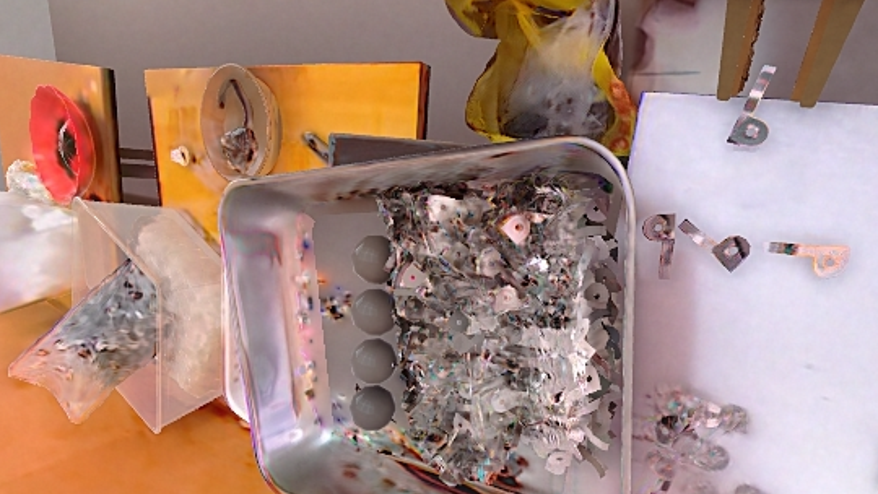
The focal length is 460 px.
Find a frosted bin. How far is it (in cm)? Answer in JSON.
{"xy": [10, 236], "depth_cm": 94.1}
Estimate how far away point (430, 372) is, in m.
0.250
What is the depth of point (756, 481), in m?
0.187
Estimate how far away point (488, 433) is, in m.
0.238
